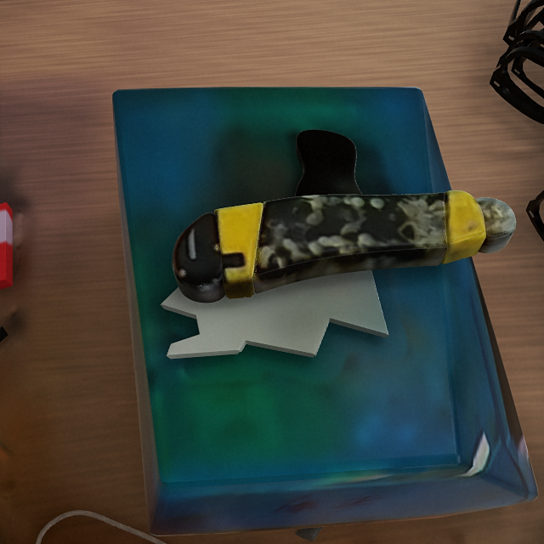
What's the camera depth reading for the jagged light-grey scrap at (302, 325)? Report lengths in inches.
11.1
Please report the distance between the lens and pixel (270, 517). Report lengths in inches.
11.8
Farther one, the thin cable at (43, 530) or pixel (507, 217)?
thin cable at (43, 530)
camera to pixel (235, 100) distance pls
Report lengths in inches.
14.9
